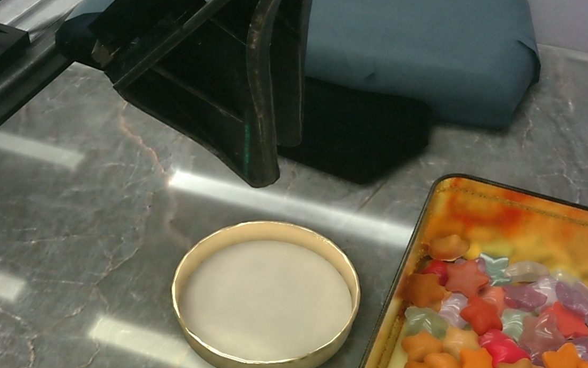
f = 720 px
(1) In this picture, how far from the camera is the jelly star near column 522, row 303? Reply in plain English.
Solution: Along the camera's viewing axis, the jelly star near column 522, row 303 is 32.4 cm out.
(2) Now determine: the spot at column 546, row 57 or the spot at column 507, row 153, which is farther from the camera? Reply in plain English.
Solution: Out of the spot at column 546, row 57 and the spot at column 507, row 153, the one further from the camera is the spot at column 546, row 57.
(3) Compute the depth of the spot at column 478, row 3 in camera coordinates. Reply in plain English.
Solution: Measured from the camera, the spot at column 478, row 3 is 50.5 cm away.
